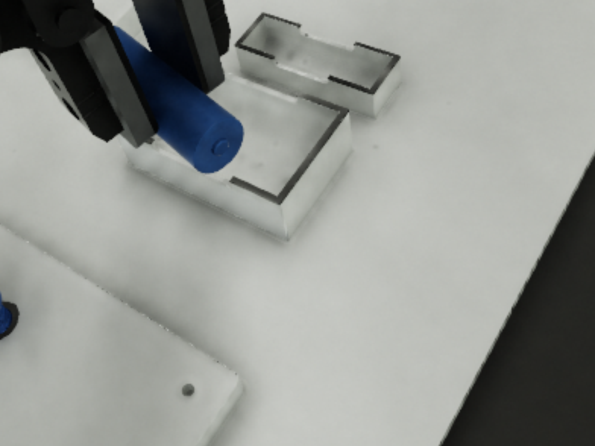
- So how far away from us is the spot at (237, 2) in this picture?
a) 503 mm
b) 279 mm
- b
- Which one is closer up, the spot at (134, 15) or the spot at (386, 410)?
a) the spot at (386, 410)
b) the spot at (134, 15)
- a
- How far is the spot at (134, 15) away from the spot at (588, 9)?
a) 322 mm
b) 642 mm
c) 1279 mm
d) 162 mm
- d
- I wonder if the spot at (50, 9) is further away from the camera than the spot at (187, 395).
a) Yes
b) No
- b
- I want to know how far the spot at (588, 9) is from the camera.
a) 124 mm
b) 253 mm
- b
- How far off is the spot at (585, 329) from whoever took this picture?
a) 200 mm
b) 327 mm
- a
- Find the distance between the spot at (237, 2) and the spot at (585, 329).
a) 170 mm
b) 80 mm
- a
